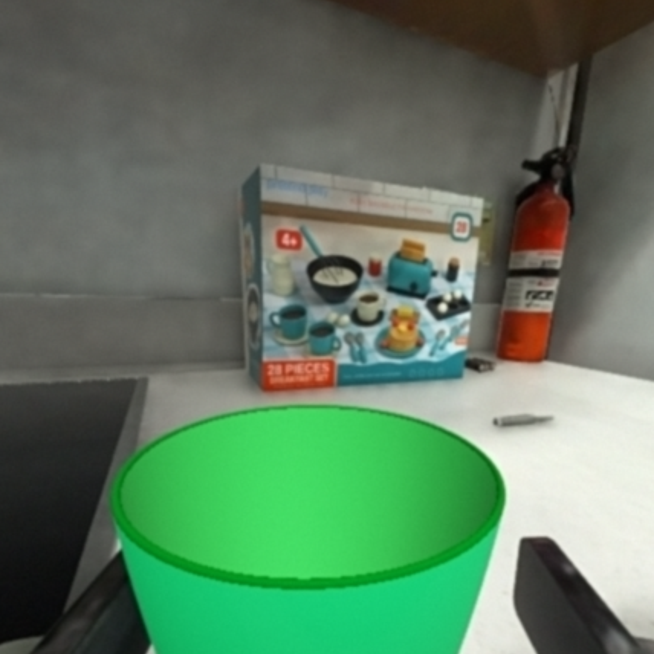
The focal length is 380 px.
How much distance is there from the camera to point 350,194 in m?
0.46

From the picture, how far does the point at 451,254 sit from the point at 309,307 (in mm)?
201

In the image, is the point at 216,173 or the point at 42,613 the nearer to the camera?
the point at 42,613

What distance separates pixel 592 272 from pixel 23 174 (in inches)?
34.25

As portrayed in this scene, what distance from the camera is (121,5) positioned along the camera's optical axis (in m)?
0.53

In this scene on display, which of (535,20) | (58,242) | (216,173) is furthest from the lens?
(535,20)

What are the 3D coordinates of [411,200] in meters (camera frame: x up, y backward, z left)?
(0.135, -0.483, -0.104)

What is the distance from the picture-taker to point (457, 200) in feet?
1.65

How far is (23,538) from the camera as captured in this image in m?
0.16

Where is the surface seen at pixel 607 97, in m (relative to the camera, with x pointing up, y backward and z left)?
(0.375, -0.723, -0.491)

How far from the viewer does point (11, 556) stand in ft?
0.48

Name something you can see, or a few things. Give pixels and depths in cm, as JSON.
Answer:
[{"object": "green cup", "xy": [286, 604], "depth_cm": 4.2}, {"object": "toy kitchen set box", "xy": [361, 321], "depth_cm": 47.3}, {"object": "fire extinguisher", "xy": [520, 327], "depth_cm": 68.2}]

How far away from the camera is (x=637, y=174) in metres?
0.66

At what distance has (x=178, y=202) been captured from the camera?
56.3cm

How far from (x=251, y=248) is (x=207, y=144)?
0.609 ft

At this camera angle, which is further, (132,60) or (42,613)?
(132,60)

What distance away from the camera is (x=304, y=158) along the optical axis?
2.041 ft

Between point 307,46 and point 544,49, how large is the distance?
380mm
